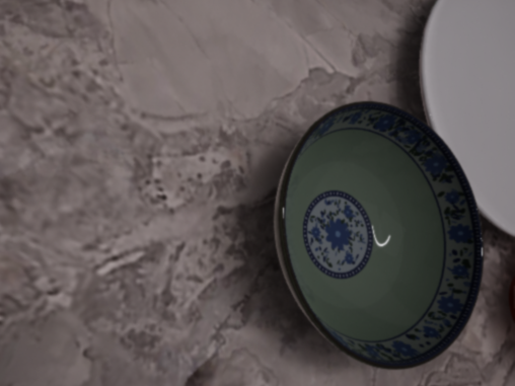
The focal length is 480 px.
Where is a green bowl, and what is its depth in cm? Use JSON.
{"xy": [366, 212], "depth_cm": 33.0}
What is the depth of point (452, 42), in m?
0.40
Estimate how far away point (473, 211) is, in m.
0.31
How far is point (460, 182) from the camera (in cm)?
31.1
